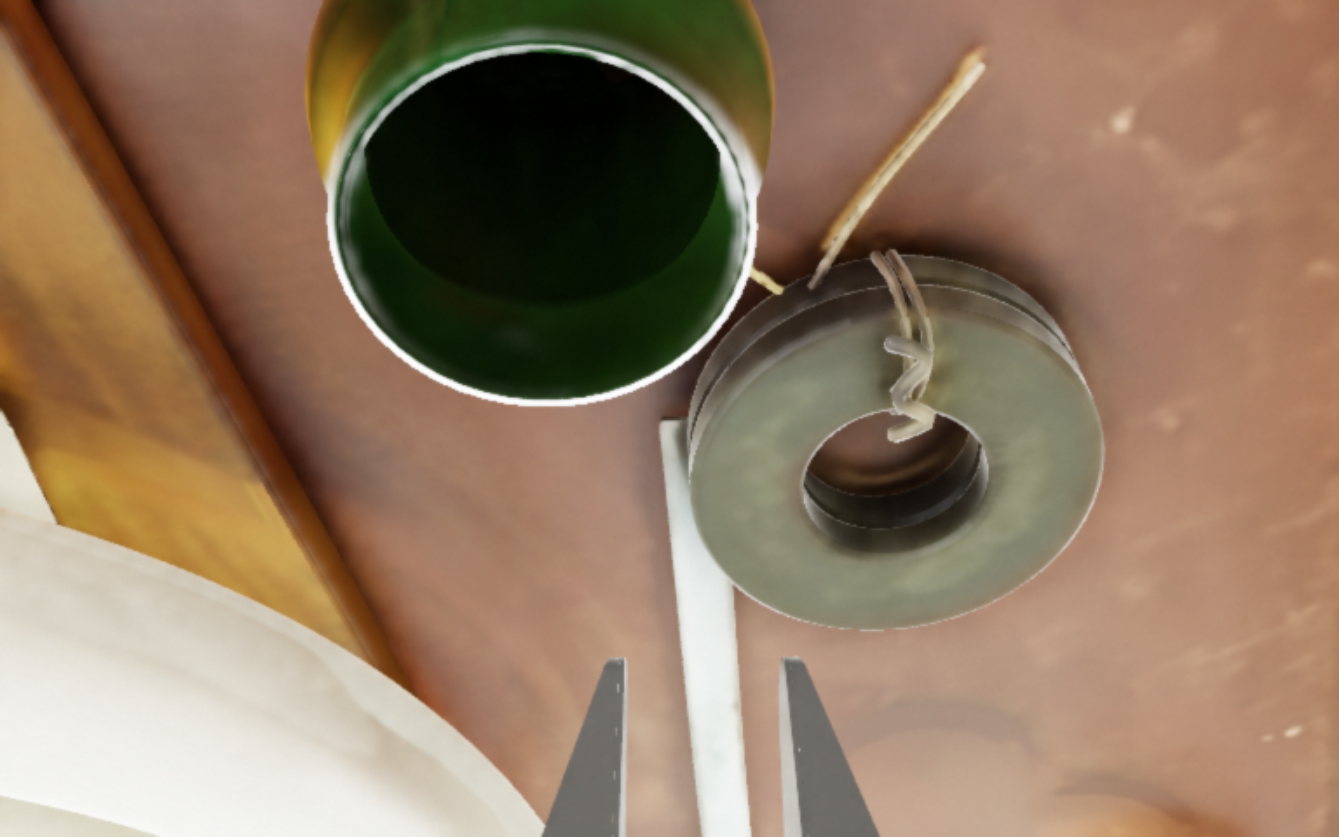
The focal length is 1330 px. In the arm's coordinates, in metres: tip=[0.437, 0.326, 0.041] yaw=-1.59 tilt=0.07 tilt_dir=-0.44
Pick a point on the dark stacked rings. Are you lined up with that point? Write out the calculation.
Dark stacked rings: at (774, 386)
Spot straight below the gripper: (666, 100)
Gap right in the picture ~ 0.017 m
Gap up in the picture ~ -0.040 m
Picture right, in the arm's axes = (cos(yaw), sin(yaw)) = (cos(-1.59), sin(-1.59)) = (-0.019, -1.000)
Picture up, in the arm's axes = (-sin(yaw), cos(yaw)) = (1.000, -0.019)
Move = gap right * picture right + gap up * picture up = 0.017 * (-0.019, -1.000) + (-0.040) * (1.000, -0.019) = (-0.040, -0.016) m
Goal = tip + move = (0.437, 0.326) + (-0.040, -0.016) = (0.397, 0.310) m
Length of the move = sqrt((-0.040)**2 + (-0.016)**2) = 0.043 m
Lined up (within 0.02 m)? 0.043 >= 0.02, so no
